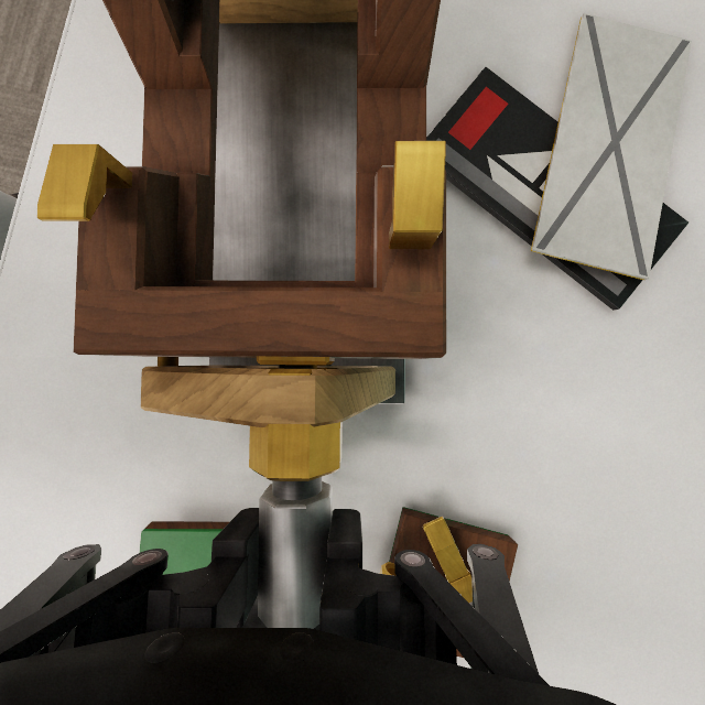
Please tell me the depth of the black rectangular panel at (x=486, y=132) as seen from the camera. Approx. 5.8 in
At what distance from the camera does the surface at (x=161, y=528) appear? Approx. 5.2 in
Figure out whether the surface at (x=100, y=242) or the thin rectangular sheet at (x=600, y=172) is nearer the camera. The surface at (x=100, y=242)
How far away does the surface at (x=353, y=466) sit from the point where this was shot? Approx. 5.8 in
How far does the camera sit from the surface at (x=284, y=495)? Approx. 2.9 in
